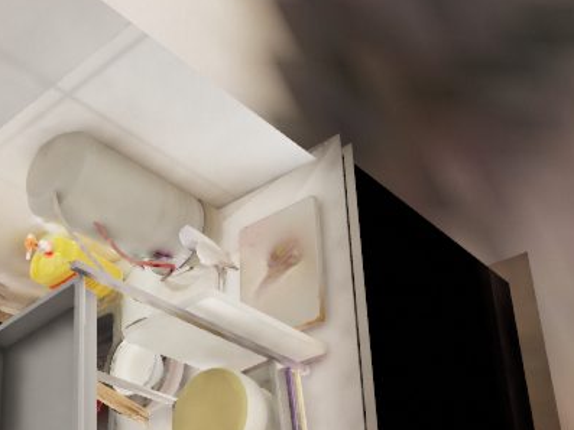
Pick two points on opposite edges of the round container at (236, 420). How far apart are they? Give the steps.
Real size: about 17.3 cm
Opposite edges: (172, 419), (274, 419)
Apparent size = 274 - 172 = 102 px
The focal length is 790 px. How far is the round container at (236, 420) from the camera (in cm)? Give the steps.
Distance = focal length * real size / apparent size = 790 * 17.3 / 102 = 134.0 cm
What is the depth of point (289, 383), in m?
1.352
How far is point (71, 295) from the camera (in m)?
1.096
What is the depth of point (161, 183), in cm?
158.0
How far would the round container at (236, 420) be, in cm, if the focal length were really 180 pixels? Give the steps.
Distance = focal length * real size / apparent size = 180 * 17.3 / 102 = 30.5 cm
